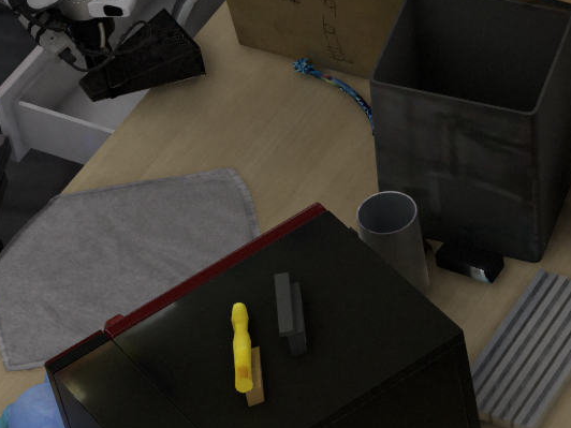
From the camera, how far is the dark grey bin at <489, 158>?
It's about 4.24 m away.
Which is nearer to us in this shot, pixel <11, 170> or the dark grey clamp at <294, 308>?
The dark grey clamp at <294, 308> is the nearer one.
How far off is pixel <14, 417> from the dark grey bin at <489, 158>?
Around 0.80 m.
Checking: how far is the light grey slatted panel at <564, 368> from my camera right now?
Estimated at 4.16 m.
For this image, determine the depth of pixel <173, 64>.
Roughly 4.74 m.
